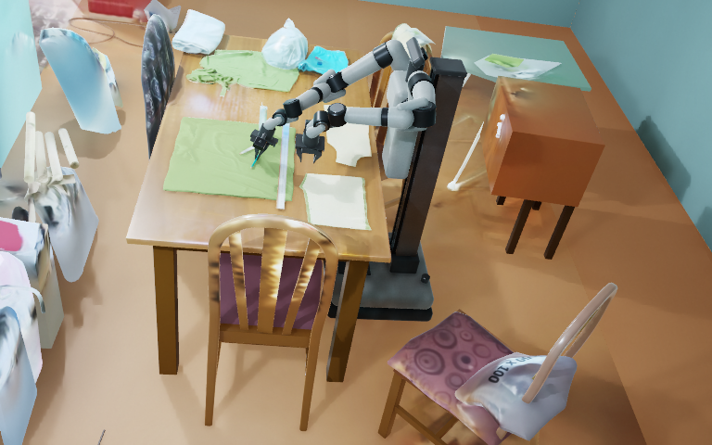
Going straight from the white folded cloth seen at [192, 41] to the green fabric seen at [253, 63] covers 1.0 ft.
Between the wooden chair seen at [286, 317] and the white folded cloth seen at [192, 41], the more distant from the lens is the white folded cloth.
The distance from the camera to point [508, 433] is 7.6 ft.
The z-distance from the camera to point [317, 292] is 8.8 ft.
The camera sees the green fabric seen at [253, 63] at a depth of 11.0 ft.
